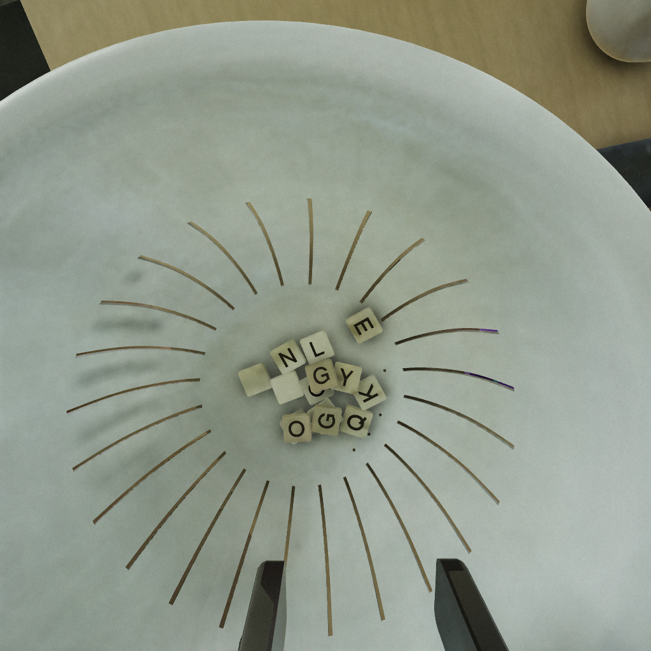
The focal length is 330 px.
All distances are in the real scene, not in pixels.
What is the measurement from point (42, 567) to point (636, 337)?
22.6 cm

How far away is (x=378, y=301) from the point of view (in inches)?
8.56

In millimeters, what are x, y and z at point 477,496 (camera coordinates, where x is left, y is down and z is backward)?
(-80, 90, -172)

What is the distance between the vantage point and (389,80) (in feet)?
0.265

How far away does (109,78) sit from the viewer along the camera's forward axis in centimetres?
8.0

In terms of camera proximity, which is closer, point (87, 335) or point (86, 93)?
point (86, 93)

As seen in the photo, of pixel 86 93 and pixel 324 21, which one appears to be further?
pixel 324 21

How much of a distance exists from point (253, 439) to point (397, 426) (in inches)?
4.01

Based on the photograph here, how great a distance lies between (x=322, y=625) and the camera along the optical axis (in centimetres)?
16.8

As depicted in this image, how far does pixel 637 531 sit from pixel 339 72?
158mm

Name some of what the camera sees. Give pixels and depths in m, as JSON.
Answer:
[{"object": "letter tile", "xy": [297, 425], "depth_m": 0.223}, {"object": "letter tiles", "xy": [369, 325], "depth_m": 0.218}]

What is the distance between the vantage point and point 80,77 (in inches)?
3.13

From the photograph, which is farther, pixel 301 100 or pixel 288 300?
pixel 288 300

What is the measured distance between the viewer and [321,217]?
16.9 cm

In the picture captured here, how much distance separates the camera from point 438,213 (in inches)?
4.77

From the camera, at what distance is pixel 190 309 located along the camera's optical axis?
0.208 m

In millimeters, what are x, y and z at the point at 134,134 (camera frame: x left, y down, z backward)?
(52, -52, -90)

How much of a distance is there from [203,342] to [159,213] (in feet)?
0.362
